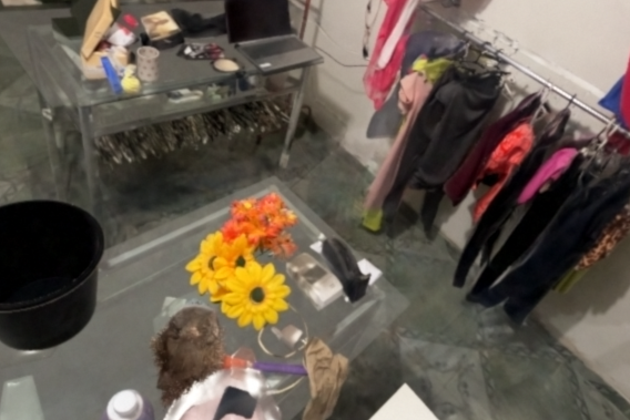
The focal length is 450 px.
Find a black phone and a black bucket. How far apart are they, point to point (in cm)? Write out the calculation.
Black phone: at (230, 405), depth ≈ 88.5 cm
Black bucket: at (32, 248), depth ≈ 94.1 cm
Gap across the image ≈ 52.8 cm
Depth gap = 94.1 - 88.5 = 5.6 cm
Distance = sqrt(gap across the image^2 + depth gap^2) = sqrt(52.8^2 + 5.6^2) = 53.1 cm
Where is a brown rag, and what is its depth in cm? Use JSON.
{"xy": [327, 367], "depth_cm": 99.1}
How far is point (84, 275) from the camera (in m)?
0.803
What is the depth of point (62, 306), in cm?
81.2
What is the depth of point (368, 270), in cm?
126.1
